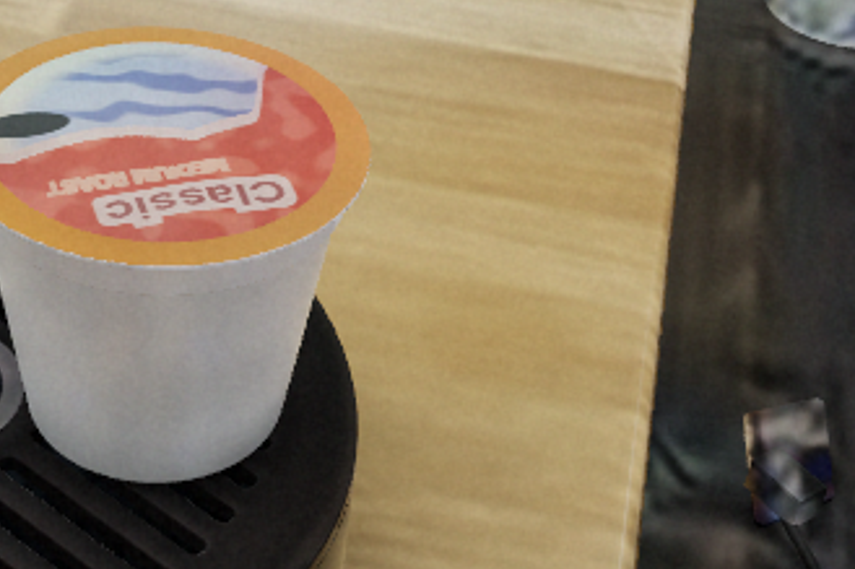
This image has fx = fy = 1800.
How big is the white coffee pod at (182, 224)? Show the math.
Real size ~ 5.8 cm
Edge pixels: (118, 28), (257, 448)
Apparent size = sqrt((257 - 118)**2 + (448 - 28)**2) = 442 px
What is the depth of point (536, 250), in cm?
33.4
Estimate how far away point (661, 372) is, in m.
1.455
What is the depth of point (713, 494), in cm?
135.4
